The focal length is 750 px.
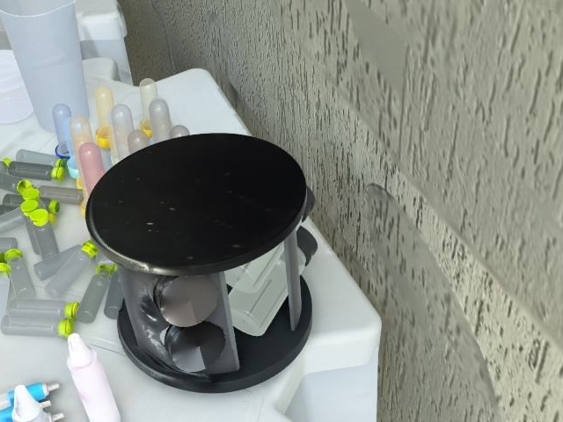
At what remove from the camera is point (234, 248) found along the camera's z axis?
22.26 inches

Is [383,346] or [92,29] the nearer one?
[383,346]

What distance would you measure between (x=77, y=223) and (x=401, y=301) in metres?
0.365

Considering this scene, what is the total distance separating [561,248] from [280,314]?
1.008 feet

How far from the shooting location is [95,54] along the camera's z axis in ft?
4.164

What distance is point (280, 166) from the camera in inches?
25.35

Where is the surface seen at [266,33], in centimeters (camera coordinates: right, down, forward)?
(-1.8, -21.1, 89.5)

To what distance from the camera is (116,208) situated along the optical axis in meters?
0.617

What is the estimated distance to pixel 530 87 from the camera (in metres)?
0.445

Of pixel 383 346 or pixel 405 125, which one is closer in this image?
pixel 405 125

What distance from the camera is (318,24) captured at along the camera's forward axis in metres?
0.736

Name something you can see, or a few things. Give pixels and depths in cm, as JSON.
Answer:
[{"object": "black round rack", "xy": [182, 207], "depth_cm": 61.0}, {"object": "vial", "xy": [71, 267], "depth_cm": 74.2}, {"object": "translucent measuring jug", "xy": [40, 54], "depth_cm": 87.6}]

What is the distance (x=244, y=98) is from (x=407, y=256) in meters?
0.461

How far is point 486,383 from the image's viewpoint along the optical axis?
60.3 cm

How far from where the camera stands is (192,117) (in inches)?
39.00

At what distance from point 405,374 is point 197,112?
446mm

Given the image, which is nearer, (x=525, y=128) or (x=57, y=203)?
(x=525, y=128)

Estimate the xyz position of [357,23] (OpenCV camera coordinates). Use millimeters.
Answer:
(66, -163, 649)
